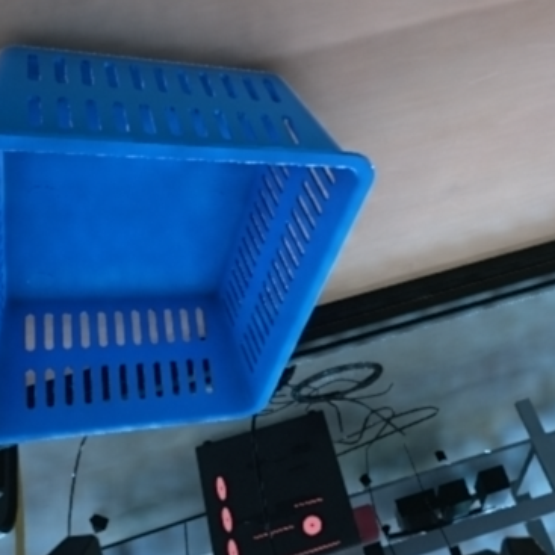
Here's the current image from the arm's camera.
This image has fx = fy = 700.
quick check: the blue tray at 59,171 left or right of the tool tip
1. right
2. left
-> 2. left
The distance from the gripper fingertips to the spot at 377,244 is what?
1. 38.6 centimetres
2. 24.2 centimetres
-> 2. 24.2 centimetres
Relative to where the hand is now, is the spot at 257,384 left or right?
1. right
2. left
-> 2. left
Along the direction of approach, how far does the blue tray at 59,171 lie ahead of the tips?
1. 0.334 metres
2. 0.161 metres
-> 2. 0.161 metres
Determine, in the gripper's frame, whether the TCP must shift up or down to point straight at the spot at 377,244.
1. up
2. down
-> 2. down
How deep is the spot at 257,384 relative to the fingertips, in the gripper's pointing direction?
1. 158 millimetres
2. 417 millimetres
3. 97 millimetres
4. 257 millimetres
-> 1. 158 millimetres
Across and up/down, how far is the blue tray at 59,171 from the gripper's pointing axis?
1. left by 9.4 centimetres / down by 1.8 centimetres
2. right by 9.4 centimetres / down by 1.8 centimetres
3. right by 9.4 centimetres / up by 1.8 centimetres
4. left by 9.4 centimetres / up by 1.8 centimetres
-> 1. left by 9.4 centimetres / down by 1.8 centimetres
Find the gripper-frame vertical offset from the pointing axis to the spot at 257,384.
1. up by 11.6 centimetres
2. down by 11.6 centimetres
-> 2. down by 11.6 centimetres
